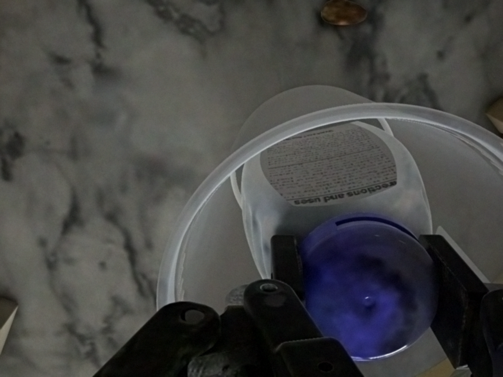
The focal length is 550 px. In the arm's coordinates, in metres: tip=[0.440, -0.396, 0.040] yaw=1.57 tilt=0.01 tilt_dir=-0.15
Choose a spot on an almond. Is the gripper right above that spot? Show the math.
Almond: pixel (330, 10)
Spot straight below the gripper: (314, 161)
Gap right in the image ≈ 0.004 m
Gap up in the image ≈ 0.070 m
Image right, in the arm's axes = (cos(yaw), sin(yaw)) = (cos(1.57), sin(1.57)) = (0.001, 1.000)
Image up, in the arm's axes = (-sin(yaw), cos(yaw)) = (-1.000, 0.001)
Move = gap right · image right + gap up · image up = 0.004 · (0.001, 1.000) + 0.070 · (-1.000, 0.001) = (-0.070, 0.004) m
Goal = tip + move = (0.440, -0.396) + (-0.070, 0.004) = (0.370, -0.392) m
Length of the move = √((-0.070)² + 0.004²) = 0.070 m
Lined up (within 0.02 m)? 0.070 ≥ 0.02, so no
